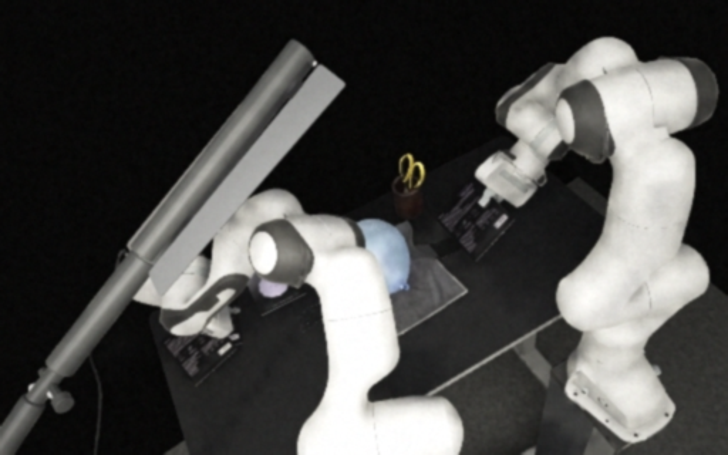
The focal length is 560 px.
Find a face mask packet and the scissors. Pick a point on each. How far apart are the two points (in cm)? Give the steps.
Face mask packet: pixel (475, 219), depth ≈ 134.4 cm
Scissors: pixel (411, 162), depth ≈ 151.6 cm
Difference across the image ≈ 21.0 cm
Depth difference = 151.6 − 134.4 = 17.2 cm
Total distance = √(difference across the image² + depth difference²) = √(21.0² + 17.2²) = 27.1 cm
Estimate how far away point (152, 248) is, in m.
0.736
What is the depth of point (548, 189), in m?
1.592
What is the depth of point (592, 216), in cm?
150.5
